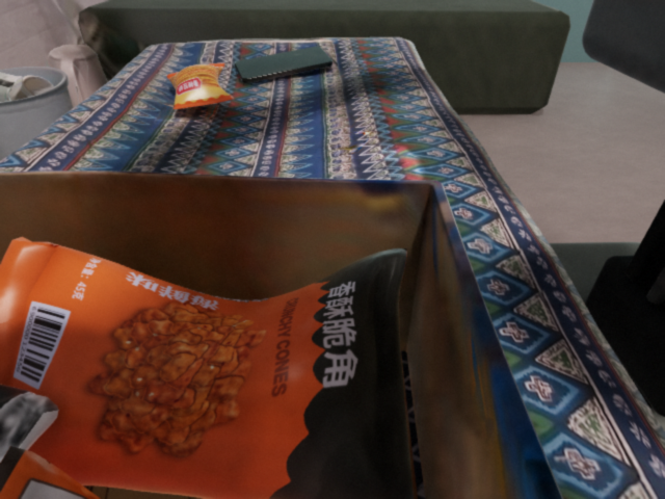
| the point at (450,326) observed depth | 15.2 centimetres |
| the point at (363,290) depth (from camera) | 15.5 centimetres |
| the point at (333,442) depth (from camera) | 13.5 centimetres |
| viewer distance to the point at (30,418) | 12.7 centimetres |
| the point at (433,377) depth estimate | 17.9 centimetres |
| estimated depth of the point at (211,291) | 23.0 centimetres |
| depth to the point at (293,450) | 12.9 centimetres |
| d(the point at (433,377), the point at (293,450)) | 7.4 centimetres |
